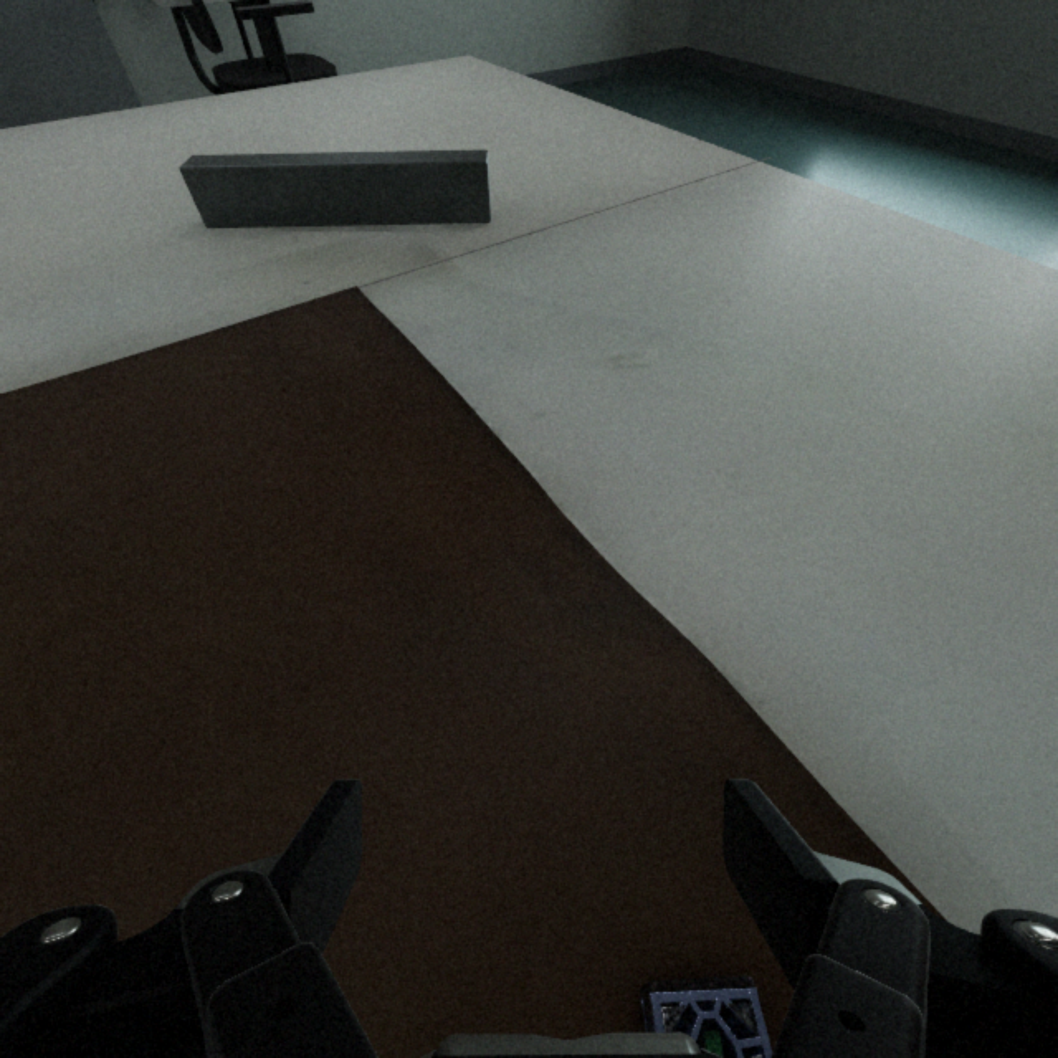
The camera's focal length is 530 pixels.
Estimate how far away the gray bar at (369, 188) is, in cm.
56.7
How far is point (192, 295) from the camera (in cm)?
50.1
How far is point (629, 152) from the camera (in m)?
0.731
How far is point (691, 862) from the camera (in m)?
0.212
